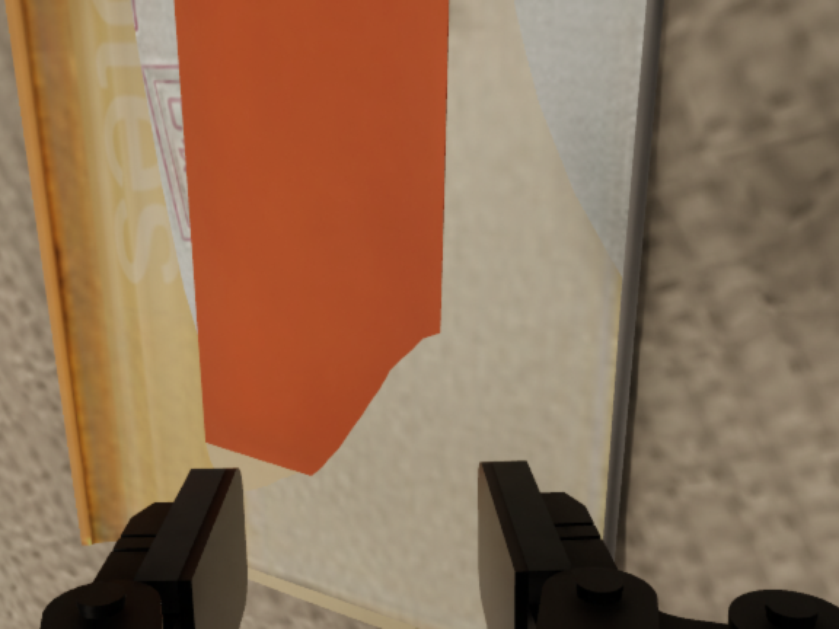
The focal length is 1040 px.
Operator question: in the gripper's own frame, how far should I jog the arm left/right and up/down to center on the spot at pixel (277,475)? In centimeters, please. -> It's 2.3 centimeters to the left and 3.4 centimeters down.
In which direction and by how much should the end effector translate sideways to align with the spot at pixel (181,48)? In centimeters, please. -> It's 4.1 centimeters to the left.
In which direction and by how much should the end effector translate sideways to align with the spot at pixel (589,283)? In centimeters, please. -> It's 4.4 centimeters to the right.
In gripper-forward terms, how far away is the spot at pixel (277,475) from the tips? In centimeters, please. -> About 10.8 centimeters.
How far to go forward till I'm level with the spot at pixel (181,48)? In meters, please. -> 0.104 meters along the approach axis.
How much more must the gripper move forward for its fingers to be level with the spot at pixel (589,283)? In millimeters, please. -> The spot at pixel (589,283) is 61 millimeters ahead.
